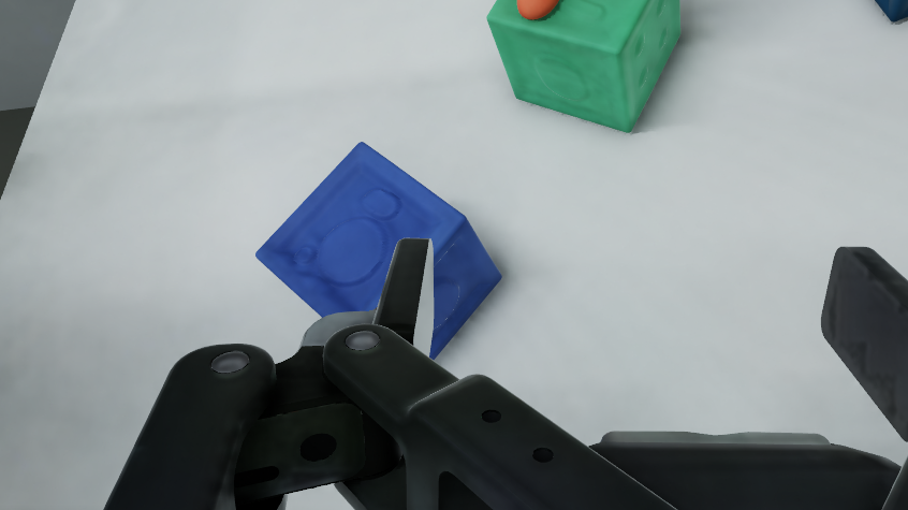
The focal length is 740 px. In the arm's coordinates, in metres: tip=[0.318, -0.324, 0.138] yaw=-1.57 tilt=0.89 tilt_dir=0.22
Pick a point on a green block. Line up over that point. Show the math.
Green block: at (620, 51)
Going straight down, the gripper lands at: (646, 366)
Offset right in the image: about 0.002 m
Offset up in the image: about 0.096 m
Image right, in the arm's axes = (cos(yaw), sin(yaw)) = (cos(-1.57), sin(-1.57)) = (0.001, -1.000)
Image up, in the arm's axes = (-sin(yaw), cos(yaw)) = (1.000, 0.001)
Move = offset right * image right + offset up * image up = 0.002 * (0.001, -1.000) + 0.096 * (1.000, 0.001) = (0.096, -0.002) m
New position = tip + move = (0.318, -0.324) + (0.096, -0.002) = (0.414, -0.326) m
Distance to move = sqrt(0.096^2 + (-0.002)^2) = 0.096 m
Lined up before the move (within 0.02 m)? 0.096 >= 0.02, so no
